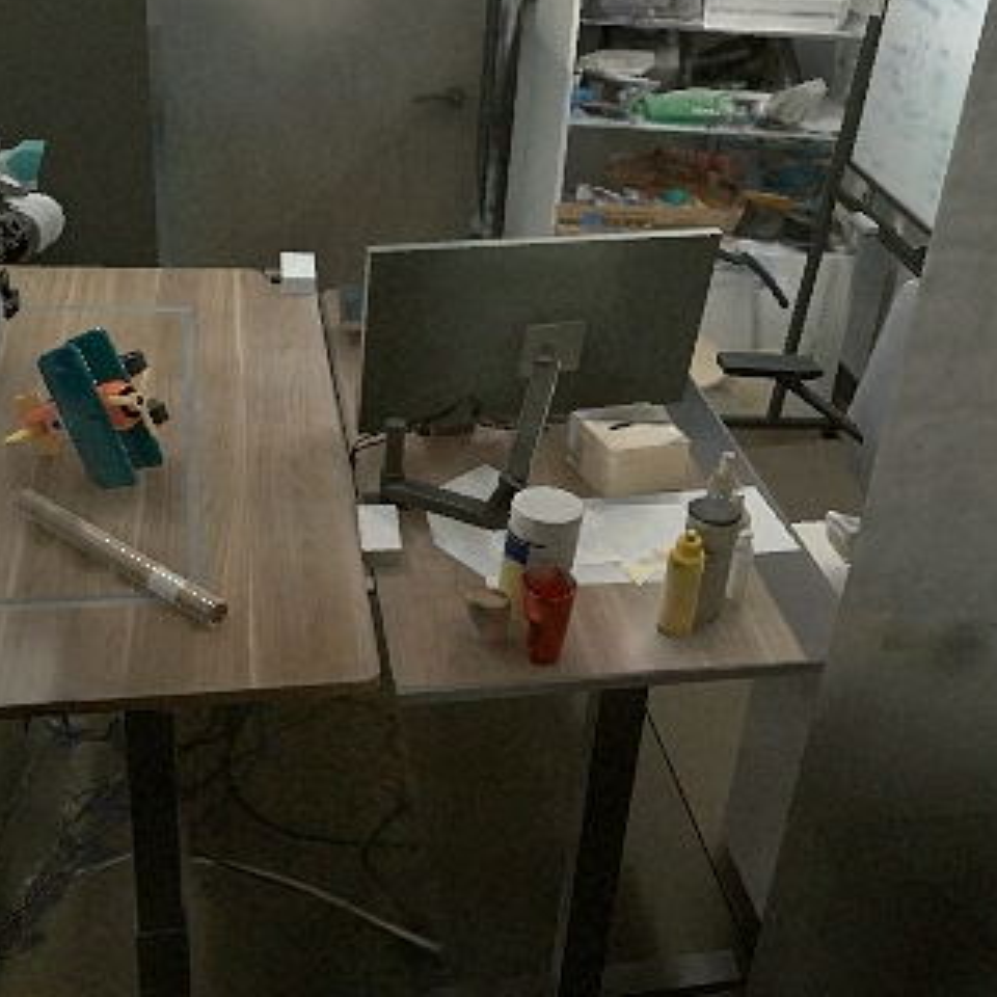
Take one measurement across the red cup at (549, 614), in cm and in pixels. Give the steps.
True span ≈ 15.1 cm
Edge pixels: (549, 564), (549, 665)
Span in the image = 665 - 564 = 101 px
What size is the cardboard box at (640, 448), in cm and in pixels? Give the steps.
True span ≈ 23.4 cm
Edge pixels: (567, 458), (688, 443)
Span in the image = sqrt((688 - 567)^2 + (458 - 443)^2) = 122 px
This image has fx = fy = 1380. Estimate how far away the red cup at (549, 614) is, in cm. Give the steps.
Depth = focal length * true span / span in the image = 1380 * 15.1 / 101 = 206.3 cm
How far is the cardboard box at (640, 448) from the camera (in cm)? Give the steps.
Depth = focal length * true span / span in the image = 1380 * 23.4 / 122 = 264.7 cm
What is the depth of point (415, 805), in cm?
294.3
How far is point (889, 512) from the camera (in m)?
1.994
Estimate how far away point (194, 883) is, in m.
2.699
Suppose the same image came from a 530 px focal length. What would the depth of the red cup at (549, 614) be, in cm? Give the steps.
Depth = focal length * true span / span in the image = 530 * 15.1 / 101 = 79.2 cm
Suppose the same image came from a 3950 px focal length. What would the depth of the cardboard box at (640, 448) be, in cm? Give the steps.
Depth = focal length * true span / span in the image = 3950 * 23.4 / 122 = 757.6 cm
